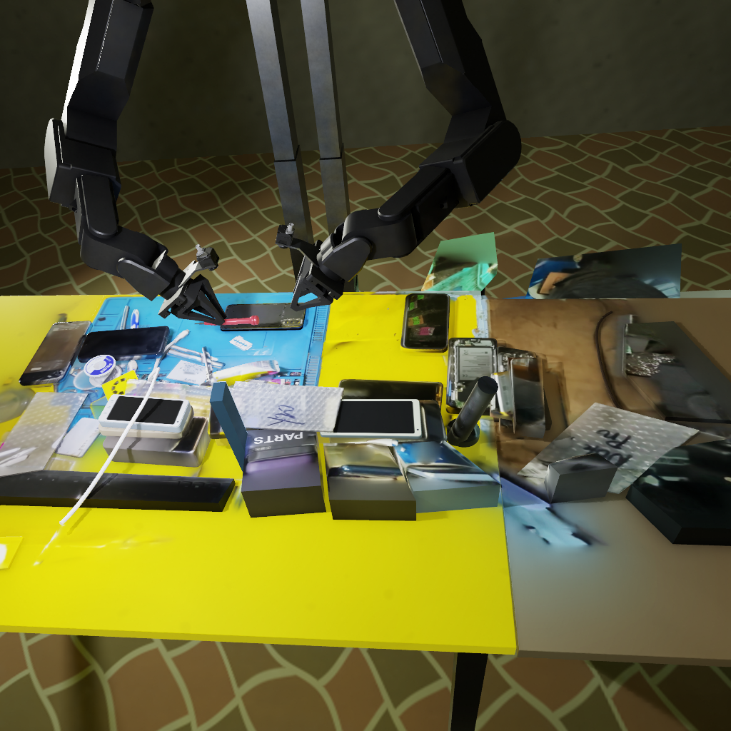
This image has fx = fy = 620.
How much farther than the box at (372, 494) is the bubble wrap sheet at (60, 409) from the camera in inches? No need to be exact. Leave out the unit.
9

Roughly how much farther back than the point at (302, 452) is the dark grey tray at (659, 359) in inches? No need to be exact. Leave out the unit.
6

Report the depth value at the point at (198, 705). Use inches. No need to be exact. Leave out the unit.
56

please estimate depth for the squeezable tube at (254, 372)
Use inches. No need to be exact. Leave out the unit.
43

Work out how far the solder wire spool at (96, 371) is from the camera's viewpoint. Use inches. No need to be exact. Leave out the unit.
43

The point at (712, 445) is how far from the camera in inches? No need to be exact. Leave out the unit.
36

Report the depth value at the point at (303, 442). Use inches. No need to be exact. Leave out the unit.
36

